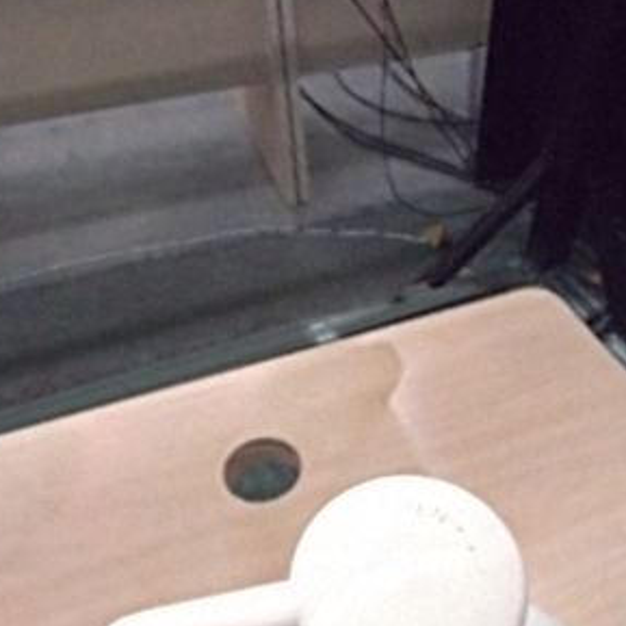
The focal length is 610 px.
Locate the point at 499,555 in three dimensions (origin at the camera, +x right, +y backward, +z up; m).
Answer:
(0.024, -0.073, -0.032)

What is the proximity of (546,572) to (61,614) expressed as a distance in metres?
0.264

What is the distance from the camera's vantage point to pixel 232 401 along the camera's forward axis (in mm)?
424

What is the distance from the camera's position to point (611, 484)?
346 mm

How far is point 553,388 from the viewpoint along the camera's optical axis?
40.8 cm

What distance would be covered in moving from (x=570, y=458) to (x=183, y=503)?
24.3cm

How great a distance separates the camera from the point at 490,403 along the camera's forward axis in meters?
0.403

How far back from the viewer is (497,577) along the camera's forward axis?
2.78 inches

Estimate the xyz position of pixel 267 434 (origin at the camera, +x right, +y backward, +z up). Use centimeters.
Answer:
(-2.8, -40.0, -8.6)

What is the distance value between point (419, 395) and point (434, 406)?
1.4 centimetres

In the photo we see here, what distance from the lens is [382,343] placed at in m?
0.456

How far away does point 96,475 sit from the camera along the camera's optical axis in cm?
38.8

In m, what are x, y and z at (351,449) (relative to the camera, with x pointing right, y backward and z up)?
(0.027, -0.385, -0.093)

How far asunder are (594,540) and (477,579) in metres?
0.304

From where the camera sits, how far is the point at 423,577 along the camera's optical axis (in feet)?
0.229

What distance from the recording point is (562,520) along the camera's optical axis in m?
0.331
